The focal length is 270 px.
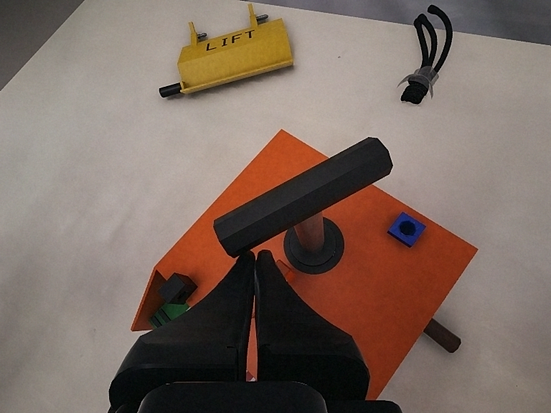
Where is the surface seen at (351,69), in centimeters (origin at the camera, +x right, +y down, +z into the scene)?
(10.5, -18.8, 37.6)

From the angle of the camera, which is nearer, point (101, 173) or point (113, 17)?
point (101, 173)

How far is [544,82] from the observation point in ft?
1.043

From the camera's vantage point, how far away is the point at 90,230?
0.359 m

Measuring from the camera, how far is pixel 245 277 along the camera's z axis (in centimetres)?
9.4

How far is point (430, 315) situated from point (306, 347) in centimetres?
14.3

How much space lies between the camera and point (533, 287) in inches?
9.77

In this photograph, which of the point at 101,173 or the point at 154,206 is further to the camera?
the point at 101,173

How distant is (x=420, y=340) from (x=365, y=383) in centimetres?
24.0

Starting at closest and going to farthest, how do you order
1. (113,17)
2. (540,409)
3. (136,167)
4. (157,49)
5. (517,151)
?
1. (540,409)
2. (517,151)
3. (136,167)
4. (157,49)
5. (113,17)

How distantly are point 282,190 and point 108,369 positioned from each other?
0.311 metres

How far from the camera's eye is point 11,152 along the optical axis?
441 mm

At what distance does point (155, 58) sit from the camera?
1.513ft

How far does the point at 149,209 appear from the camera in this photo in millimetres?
354

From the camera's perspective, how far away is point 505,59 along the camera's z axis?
33.9 cm

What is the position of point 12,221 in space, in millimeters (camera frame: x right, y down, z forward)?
(-373, 22, 388)

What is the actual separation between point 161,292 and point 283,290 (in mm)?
124
